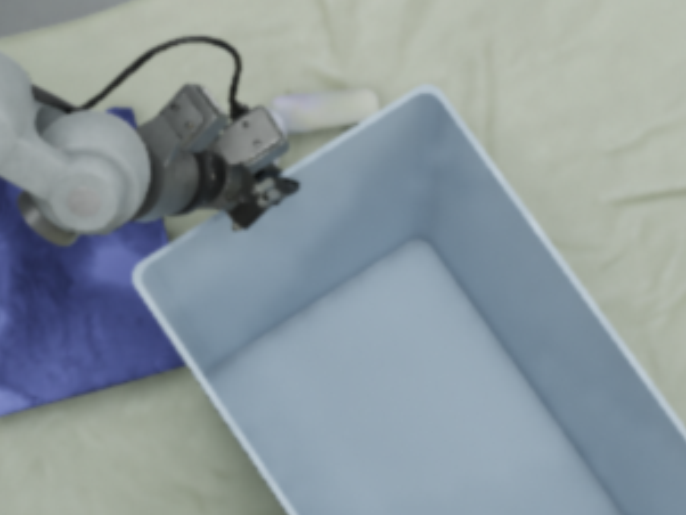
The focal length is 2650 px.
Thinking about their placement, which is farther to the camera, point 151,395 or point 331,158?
point 151,395

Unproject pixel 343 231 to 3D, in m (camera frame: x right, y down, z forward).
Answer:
(0.000, -0.025, 2.520)

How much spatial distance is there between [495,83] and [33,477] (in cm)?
61.6

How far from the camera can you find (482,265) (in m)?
2.521

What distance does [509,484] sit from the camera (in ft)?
8.447

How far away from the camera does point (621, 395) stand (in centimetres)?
235.0

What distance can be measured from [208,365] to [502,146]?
379mm

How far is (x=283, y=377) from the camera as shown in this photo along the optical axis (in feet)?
8.572

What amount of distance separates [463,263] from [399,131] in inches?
8.79

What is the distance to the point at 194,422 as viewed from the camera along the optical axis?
2619 millimetres

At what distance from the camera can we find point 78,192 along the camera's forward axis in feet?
6.742

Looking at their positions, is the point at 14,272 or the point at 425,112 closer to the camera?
the point at 425,112

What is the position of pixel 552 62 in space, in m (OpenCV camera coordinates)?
(0.216, -0.201, 2.724)

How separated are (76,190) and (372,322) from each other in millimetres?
630

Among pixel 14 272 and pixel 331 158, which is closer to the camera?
pixel 331 158

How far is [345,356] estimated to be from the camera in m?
2.617

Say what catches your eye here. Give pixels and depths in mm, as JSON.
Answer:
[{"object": "plastic storage box", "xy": [472, 342], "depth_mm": 2618}]

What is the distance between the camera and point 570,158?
269.1 centimetres
